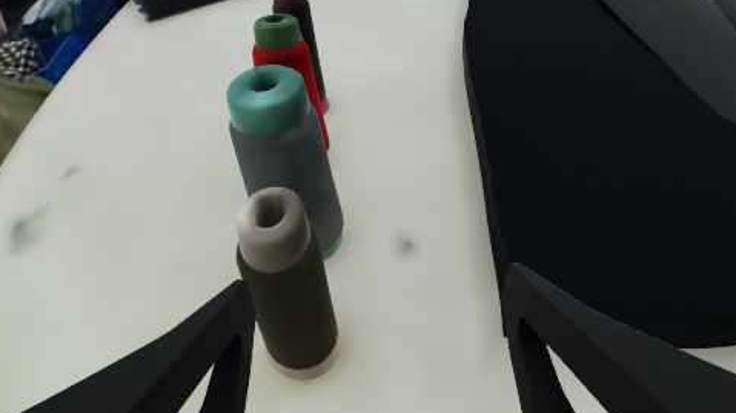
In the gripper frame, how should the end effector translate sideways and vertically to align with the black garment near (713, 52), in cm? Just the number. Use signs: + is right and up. 33.8, 3.1
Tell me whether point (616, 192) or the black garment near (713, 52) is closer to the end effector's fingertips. point (616, 192)
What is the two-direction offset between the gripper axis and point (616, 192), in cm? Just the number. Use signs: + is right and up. 14.5, -3.8
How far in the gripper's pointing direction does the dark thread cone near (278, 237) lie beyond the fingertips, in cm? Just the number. 2.6
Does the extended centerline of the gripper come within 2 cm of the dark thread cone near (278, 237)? Nope.
